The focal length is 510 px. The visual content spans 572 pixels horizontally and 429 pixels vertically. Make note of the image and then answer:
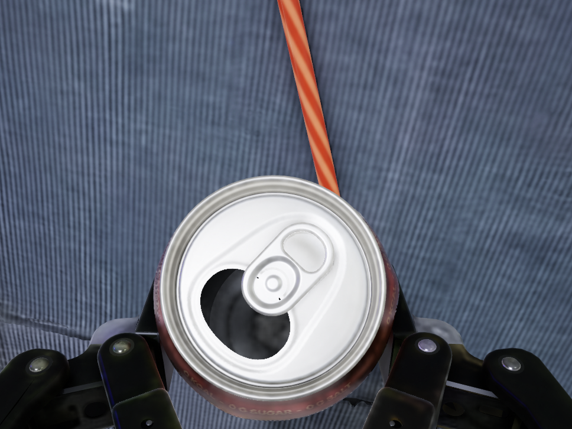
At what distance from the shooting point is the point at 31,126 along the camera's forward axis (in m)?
0.254

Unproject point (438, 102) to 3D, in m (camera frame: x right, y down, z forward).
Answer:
(0.066, -0.048, 0.222)

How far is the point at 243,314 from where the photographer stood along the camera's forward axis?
0.777 ft

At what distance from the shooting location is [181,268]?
12.9 centimetres

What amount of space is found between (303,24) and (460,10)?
6.2cm

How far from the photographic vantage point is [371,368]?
0.132 m

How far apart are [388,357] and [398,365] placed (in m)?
0.021

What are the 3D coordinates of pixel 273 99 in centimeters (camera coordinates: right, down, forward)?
(-0.5, -5.2, 23.1)

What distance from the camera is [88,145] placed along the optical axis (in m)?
0.255

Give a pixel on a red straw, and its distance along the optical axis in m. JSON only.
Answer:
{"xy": [301, 44], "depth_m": 0.211}

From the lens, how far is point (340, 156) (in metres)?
0.239

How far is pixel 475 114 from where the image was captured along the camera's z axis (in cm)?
22.2

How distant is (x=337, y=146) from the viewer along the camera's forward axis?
0.237 metres

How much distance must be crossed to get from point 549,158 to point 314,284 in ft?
0.504

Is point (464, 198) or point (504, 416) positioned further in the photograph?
point (464, 198)

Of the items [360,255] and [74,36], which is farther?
[74,36]

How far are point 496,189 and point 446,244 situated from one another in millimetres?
36

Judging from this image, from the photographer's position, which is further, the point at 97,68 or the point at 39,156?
the point at 39,156
